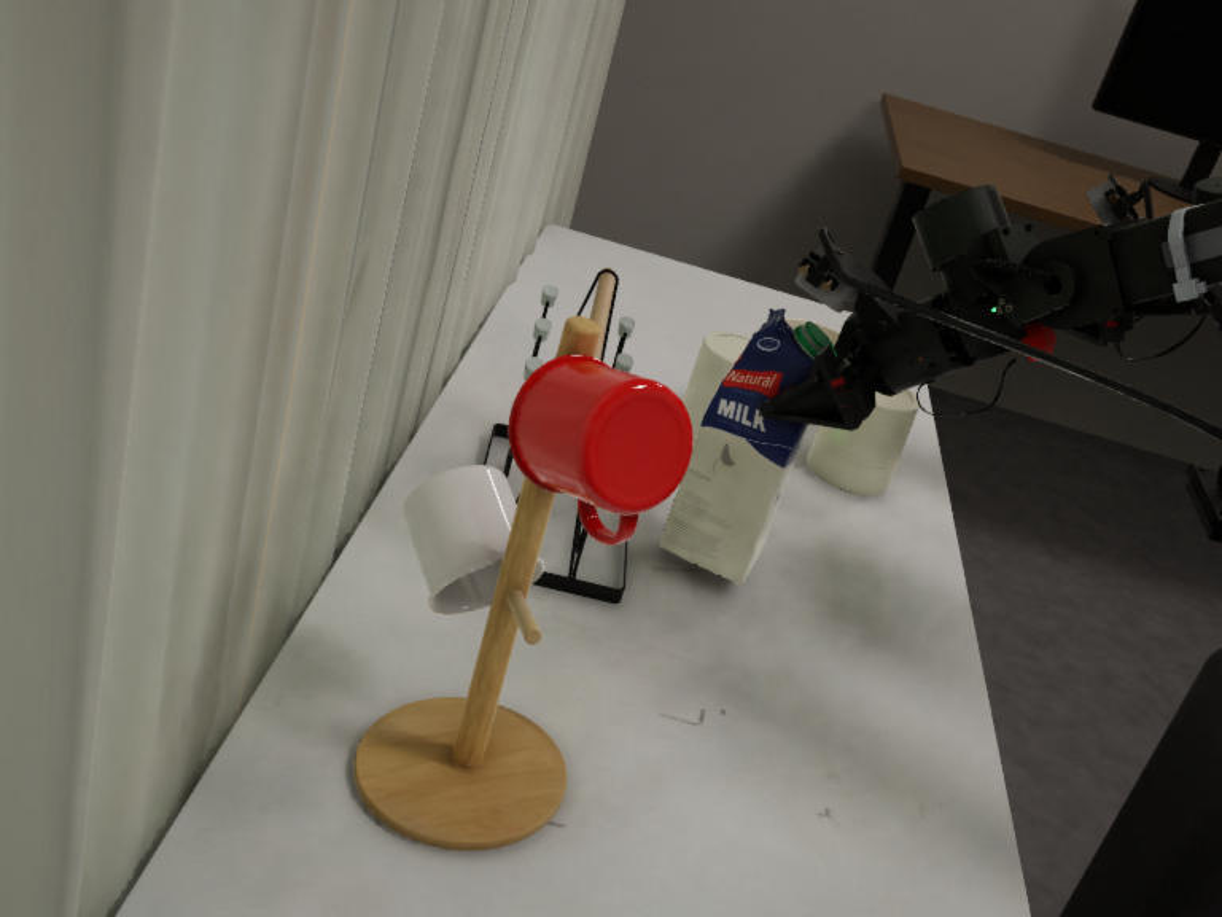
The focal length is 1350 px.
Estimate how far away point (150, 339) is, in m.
0.528
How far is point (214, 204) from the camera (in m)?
0.542
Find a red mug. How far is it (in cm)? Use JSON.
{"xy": [624, 451], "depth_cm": 64.3}
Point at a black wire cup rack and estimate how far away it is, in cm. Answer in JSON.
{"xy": [602, 593], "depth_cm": 104.4}
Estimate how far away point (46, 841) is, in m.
0.538
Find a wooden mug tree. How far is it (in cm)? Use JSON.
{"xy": [502, 771], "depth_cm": 84.0}
